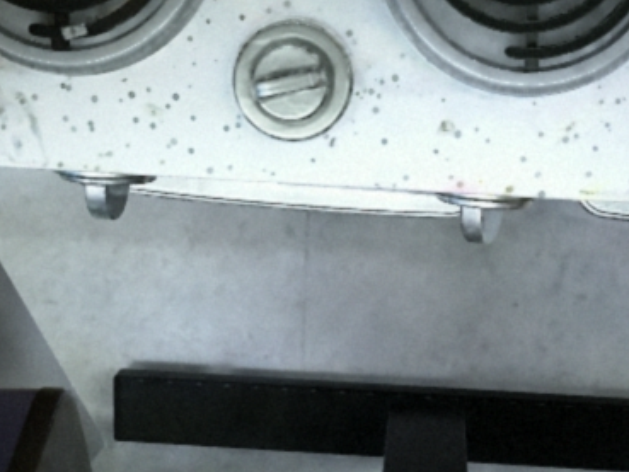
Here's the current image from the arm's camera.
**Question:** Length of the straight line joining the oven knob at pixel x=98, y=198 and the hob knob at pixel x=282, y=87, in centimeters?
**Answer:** ~12.7 cm

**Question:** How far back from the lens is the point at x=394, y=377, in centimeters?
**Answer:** ~112.3 cm

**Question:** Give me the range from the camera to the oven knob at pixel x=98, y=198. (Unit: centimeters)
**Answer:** ~56.5 cm

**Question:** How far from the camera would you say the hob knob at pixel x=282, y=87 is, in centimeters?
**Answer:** ~49.0 cm

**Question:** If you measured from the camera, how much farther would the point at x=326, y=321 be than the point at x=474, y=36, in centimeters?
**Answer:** ~62.7 cm

